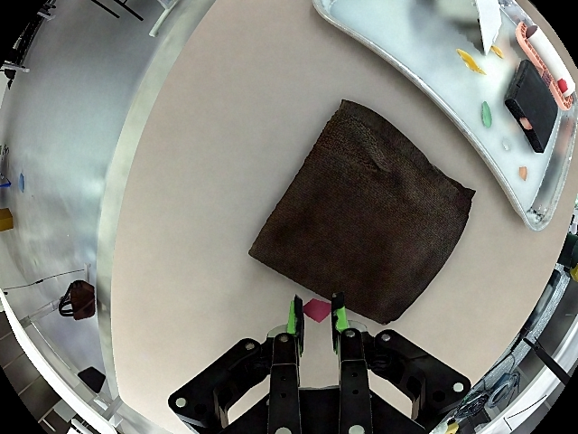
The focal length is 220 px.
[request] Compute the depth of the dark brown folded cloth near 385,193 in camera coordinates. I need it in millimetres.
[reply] around 171 mm
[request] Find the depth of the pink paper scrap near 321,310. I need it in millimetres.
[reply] around 152 mm
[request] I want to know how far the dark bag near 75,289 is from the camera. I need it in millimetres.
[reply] around 1097 mm
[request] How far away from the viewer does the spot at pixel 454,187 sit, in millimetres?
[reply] around 164 mm
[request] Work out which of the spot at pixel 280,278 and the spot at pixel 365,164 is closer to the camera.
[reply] the spot at pixel 365,164
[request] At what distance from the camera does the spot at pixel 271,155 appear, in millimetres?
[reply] around 184 mm
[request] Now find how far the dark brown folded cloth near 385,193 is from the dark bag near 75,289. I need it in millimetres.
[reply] around 2046 mm
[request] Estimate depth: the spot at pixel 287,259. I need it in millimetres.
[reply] around 187 mm
